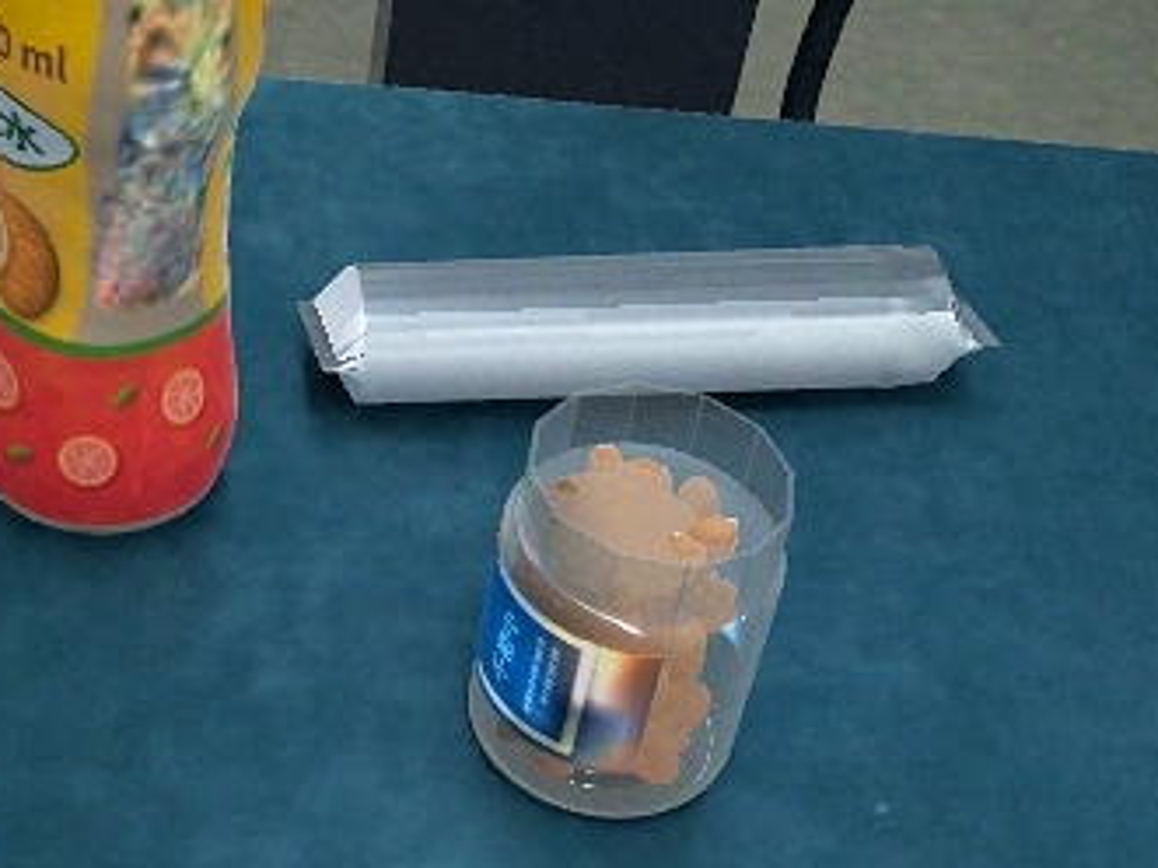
Input: Compute the depth of the juice bottle in camera coordinates. In centimeters, please.
Output: 51.0
Input: How far should the jaws open to grab the clear jar, in centimeters?
Output: 6.4
Input: What's the as-the-crow-flies distance from the wrapped biscuit pack @ (722, 330) to the juice bottle @ (148, 127), in centimeters?
Output: 19.8
Input: depth of the wrapped biscuit pack
In centimeters, please.
Output: 65.3
